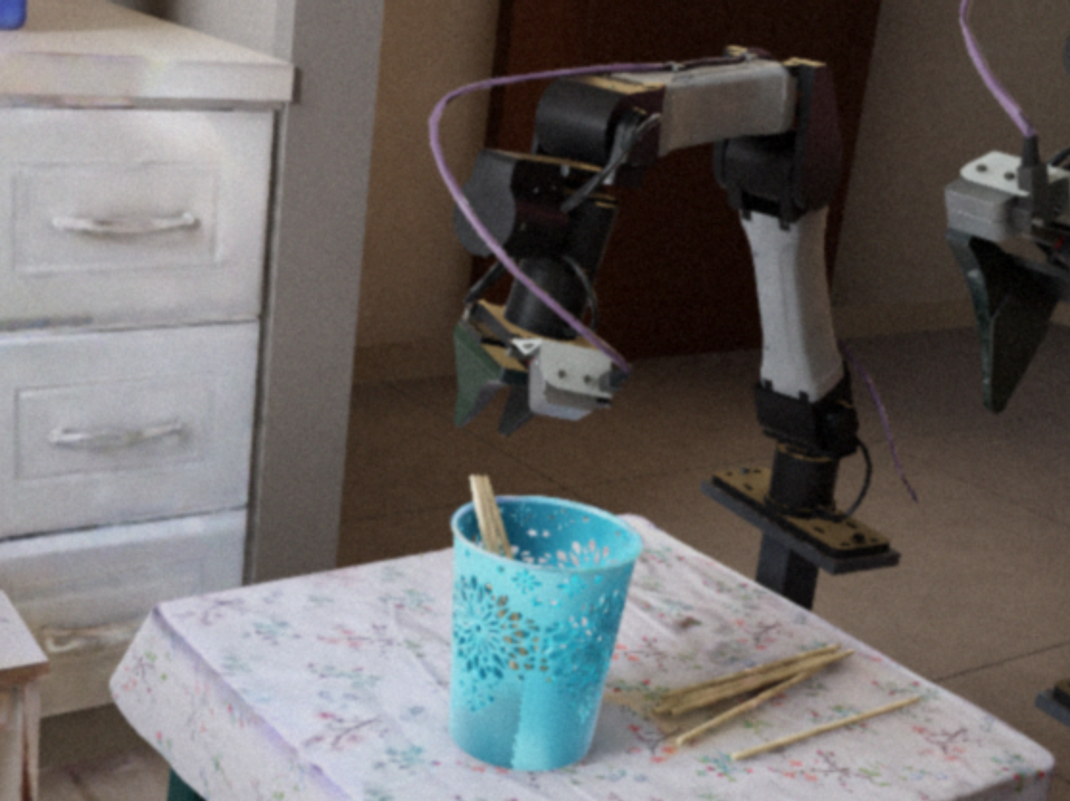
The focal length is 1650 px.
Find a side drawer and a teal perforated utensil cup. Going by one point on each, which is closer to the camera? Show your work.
Side drawer: at (129, 435), depth ≈ 166.5 cm
Teal perforated utensil cup: at (563, 730), depth ≈ 111.3 cm
Comparison: 111.3 < 166.5
Closer to the camera: teal perforated utensil cup
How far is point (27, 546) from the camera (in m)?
1.666
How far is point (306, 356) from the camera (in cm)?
178.8
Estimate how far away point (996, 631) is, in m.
2.495
